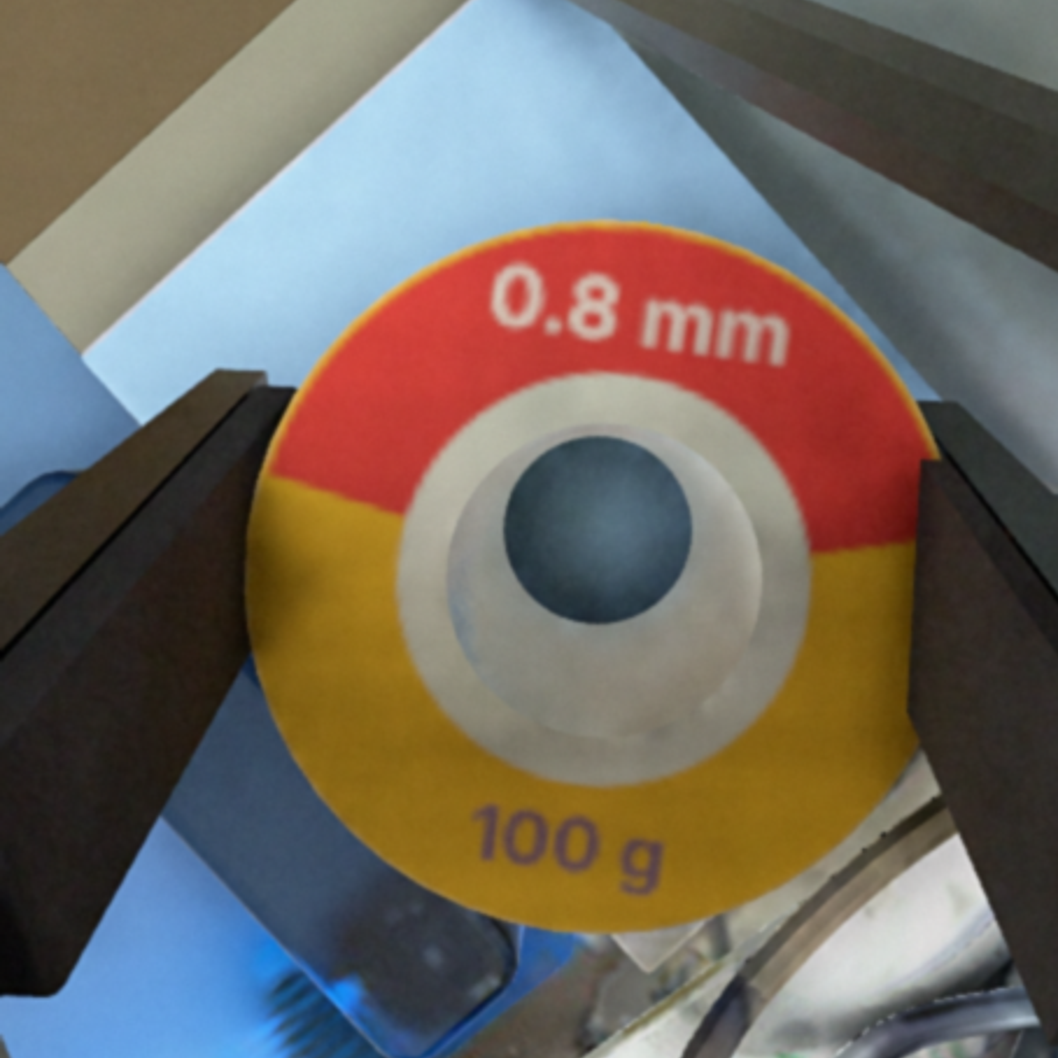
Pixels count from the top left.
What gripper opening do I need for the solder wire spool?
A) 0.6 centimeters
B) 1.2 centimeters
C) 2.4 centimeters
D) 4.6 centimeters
D

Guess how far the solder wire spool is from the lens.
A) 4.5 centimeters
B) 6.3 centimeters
B

